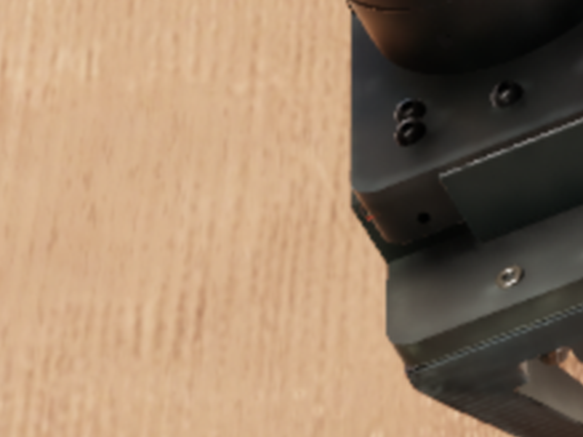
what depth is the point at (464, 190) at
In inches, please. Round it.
44 inches

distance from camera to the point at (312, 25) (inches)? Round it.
56 inches

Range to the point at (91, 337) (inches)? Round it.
54 inches

